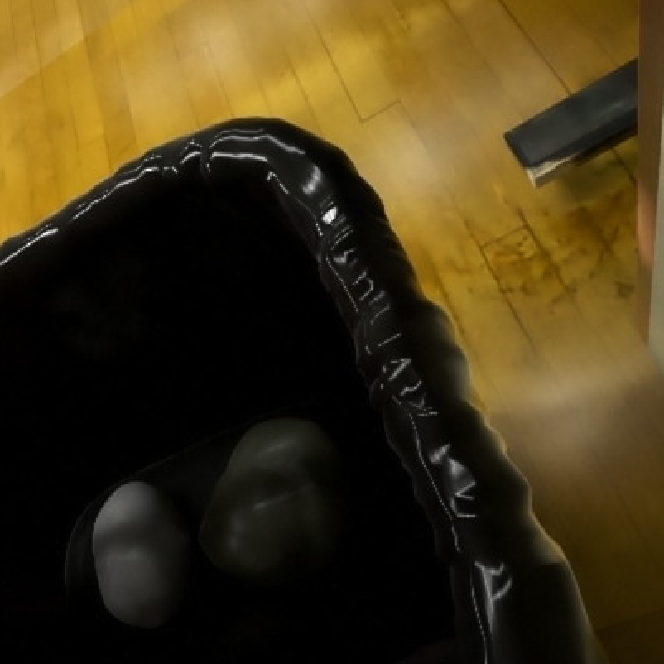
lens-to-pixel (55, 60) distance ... 46.5 inches
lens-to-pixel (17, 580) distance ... 18.6 inches
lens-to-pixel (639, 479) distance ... 25.2 inches
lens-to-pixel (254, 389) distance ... 18.5 inches
